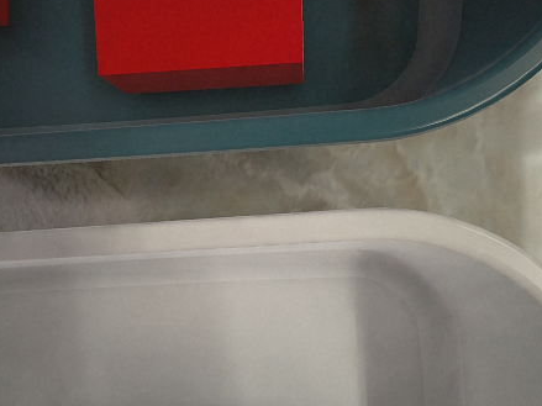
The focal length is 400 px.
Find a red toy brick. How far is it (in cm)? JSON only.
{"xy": [184, 37], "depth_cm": 12.1}
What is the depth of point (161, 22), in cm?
12.1
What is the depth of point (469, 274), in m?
0.099
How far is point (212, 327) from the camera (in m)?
0.151
